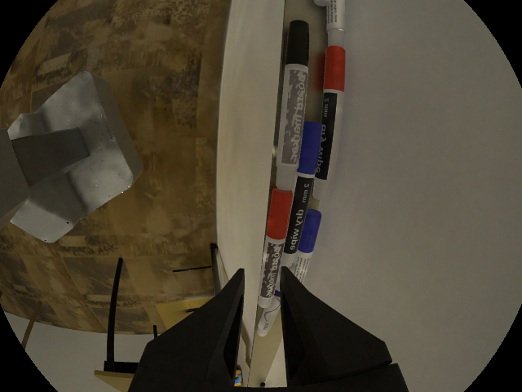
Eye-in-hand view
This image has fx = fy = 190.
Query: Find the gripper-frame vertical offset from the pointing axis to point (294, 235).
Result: down 1.0 centimeters
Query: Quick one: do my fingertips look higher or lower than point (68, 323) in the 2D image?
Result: higher
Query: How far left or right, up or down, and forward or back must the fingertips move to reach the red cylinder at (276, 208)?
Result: right 1.1 centimeters, up 1.9 centimeters, forward 5.5 centimeters
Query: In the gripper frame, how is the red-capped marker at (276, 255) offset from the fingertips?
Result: right 1.2 centimeters, down 2.6 centimeters, forward 5.3 centimeters
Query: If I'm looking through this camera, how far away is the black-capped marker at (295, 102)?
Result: 12.5 centimeters
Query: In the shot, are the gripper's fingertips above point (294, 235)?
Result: no
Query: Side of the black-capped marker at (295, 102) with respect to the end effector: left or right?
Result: right
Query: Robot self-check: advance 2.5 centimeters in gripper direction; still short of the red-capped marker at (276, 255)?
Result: yes
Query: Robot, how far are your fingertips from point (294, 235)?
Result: 6.8 centimeters
